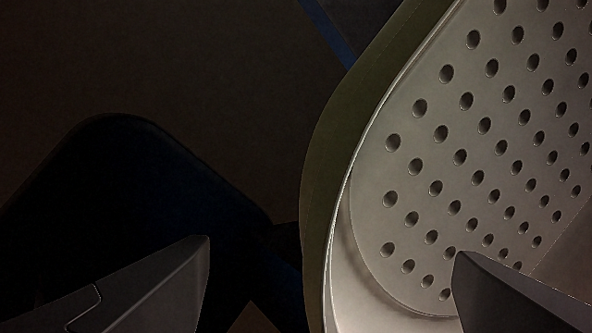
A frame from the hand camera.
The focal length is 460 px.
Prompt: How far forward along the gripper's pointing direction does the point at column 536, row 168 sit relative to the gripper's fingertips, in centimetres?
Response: 10.0 cm

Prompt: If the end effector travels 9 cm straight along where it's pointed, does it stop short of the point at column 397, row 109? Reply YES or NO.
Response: NO

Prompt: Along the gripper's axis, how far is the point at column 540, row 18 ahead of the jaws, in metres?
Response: 0.089 m

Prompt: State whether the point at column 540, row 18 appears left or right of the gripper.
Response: right

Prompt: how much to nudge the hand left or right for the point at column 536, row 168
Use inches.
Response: right by 3.9 in

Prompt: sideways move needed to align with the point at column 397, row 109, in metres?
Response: right by 0.026 m

